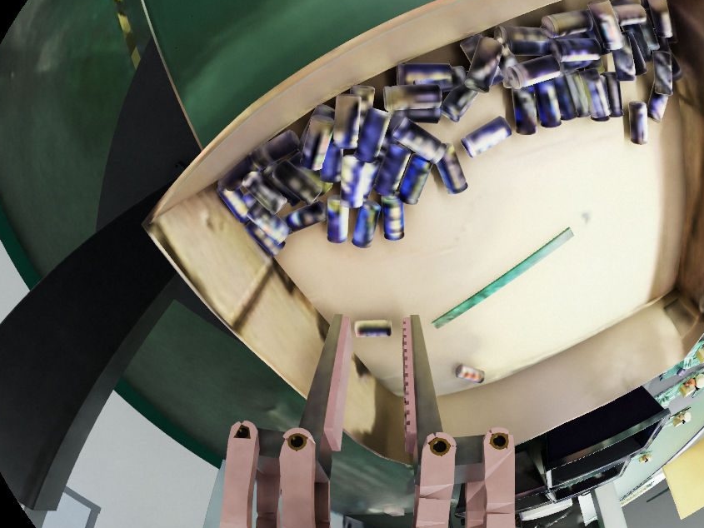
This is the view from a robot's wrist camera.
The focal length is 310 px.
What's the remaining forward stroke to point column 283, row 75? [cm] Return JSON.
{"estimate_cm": 1.7}
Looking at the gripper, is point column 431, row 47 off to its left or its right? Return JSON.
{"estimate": "right"}
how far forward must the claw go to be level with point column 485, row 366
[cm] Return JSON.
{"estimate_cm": 1.5}
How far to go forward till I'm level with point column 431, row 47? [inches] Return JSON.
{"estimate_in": 0.3}
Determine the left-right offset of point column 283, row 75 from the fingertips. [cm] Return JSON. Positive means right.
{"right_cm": -3.3}
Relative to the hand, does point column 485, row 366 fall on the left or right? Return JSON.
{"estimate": "right"}
